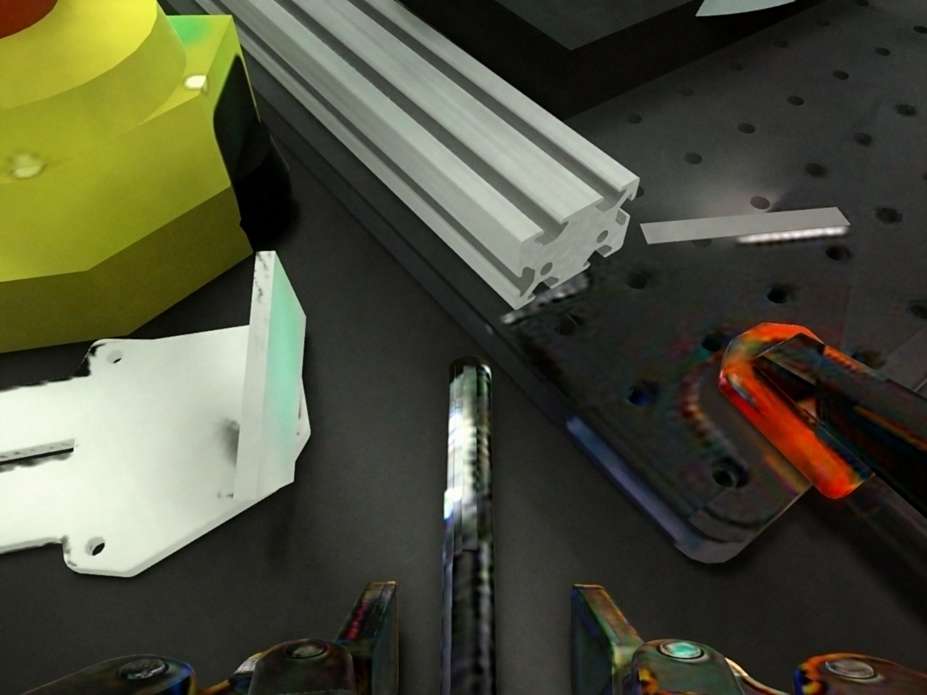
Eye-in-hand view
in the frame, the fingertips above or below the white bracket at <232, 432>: Below
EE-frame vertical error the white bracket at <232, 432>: Up: 4 cm
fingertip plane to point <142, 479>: 2 cm
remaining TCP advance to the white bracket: 3 cm
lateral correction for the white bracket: Left
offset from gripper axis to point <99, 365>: Left: 9 cm and up: 5 cm
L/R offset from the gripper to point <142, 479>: Left: 8 cm
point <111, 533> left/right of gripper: Left
